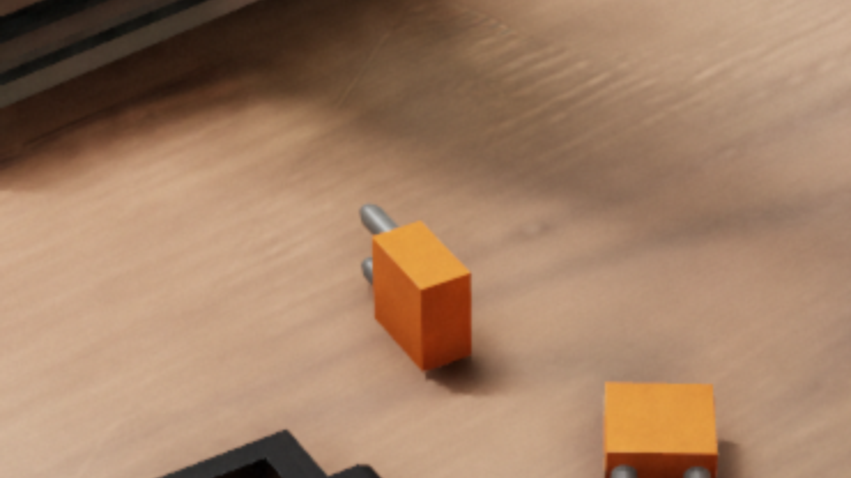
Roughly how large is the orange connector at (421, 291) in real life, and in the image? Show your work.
True size ≈ 3.1 cm
Edge pixels: (403, 225), (443, 365)
Size in pixels = √((443 − 403)² + (365 − 225)²) = 146 px
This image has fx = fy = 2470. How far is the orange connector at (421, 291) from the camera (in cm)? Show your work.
Distance = focal length × true size ÷ size in pixels = 2470 × 3.1 ÷ 146 = 52.4 cm
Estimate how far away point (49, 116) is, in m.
0.598
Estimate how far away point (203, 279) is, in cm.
54.7
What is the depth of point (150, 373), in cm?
52.0
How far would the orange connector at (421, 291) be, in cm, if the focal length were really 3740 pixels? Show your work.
Distance = focal length × true size ÷ size in pixels = 3740 × 3.1 ÷ 146 = 79.4 cm
